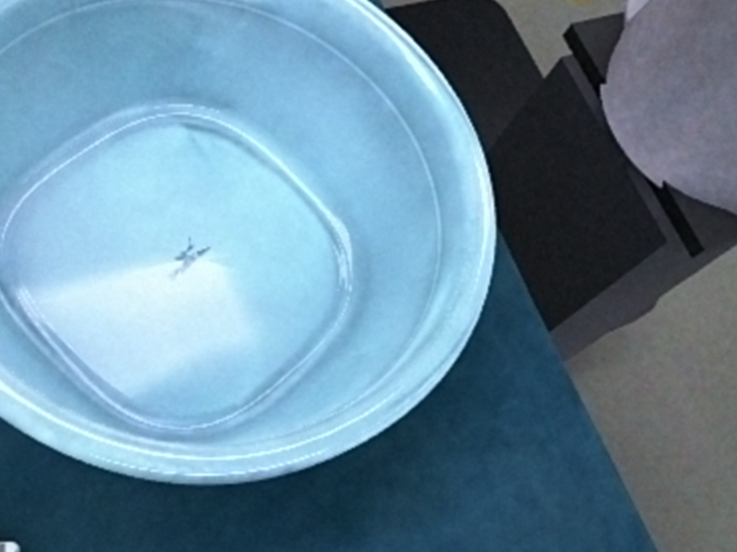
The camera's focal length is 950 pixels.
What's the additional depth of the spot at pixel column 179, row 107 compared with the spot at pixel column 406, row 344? About 9 centimetres.
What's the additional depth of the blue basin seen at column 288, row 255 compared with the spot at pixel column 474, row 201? About 7 centimetres.
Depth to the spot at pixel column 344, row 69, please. About 48 centimetres.
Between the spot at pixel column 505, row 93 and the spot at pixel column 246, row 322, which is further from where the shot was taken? The spot at pixel column 505, row 93.
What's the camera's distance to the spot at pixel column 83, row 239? About 46 centimetres.
